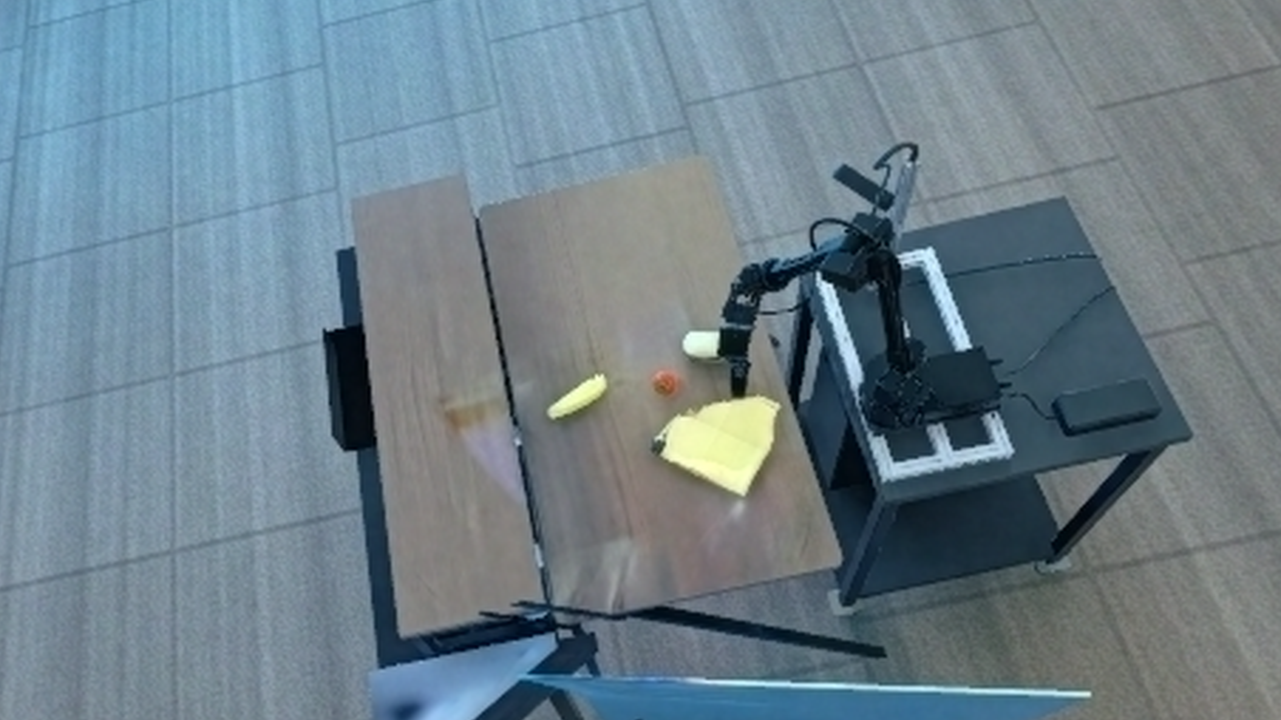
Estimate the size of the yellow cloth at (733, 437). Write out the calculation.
Actual size ≈ 14.0 cm
Opposite edges: (686, 413), (767, 454)
Size in the image = √((767 - 686)² + (454 - 413)²) = 91 px
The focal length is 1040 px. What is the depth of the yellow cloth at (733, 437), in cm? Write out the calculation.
Depth = focal length × actual size / size in the image = 1040 × 14.0 / 91 = 160.0 cm
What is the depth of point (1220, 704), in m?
2.024
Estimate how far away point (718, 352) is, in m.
1.600
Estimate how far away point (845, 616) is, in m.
2.208
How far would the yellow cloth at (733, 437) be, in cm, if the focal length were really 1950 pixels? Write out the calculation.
Depth = focal length × actual size / size in the image = 1950 × 14.0 / 91 = 300.0 cm
